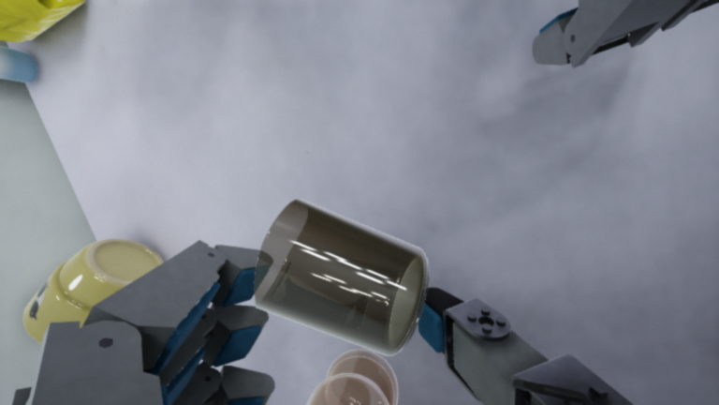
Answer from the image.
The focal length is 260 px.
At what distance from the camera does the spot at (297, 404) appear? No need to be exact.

11 inches.

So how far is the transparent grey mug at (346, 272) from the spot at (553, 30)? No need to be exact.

6 inches.

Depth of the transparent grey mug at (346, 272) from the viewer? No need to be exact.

5 inches.

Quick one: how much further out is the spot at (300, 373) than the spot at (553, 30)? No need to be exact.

6 inches.

